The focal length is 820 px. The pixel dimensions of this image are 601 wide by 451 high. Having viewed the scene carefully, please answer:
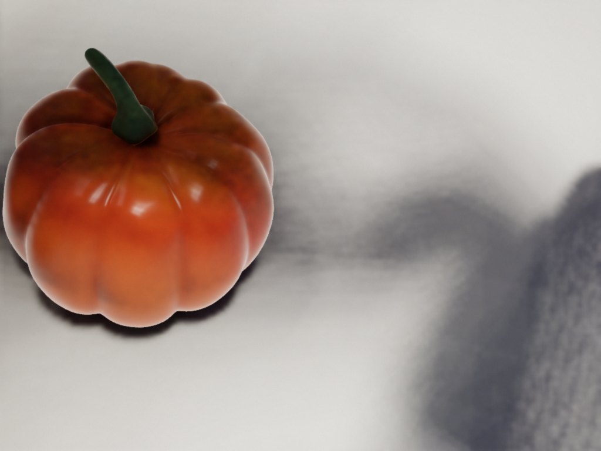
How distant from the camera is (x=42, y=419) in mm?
246

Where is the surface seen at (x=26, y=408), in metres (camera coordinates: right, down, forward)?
(-0.082, 0.055, 0.248)

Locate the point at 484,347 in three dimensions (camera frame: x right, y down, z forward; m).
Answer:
(0.061, 0.041, 0.275)

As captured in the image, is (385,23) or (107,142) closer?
(107,142)

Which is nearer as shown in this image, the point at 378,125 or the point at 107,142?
the point at 107,142

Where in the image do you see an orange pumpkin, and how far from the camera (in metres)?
[121, 241], 0.230 metres

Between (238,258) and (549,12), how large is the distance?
23.5 cm

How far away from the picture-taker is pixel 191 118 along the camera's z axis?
0.253 meters

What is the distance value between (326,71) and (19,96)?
0.422ft

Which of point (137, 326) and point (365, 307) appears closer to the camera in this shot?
point (137, 326)

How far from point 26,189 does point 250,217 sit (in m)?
0.066

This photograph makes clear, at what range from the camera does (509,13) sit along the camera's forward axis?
396 mm

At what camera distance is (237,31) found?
1.217 feet

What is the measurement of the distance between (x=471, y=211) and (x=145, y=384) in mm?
138

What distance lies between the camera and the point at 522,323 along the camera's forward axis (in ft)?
0.925

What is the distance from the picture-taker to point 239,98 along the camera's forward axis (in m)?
0.343

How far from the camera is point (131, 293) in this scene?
239 millimetres

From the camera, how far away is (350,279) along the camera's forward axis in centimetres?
28.8
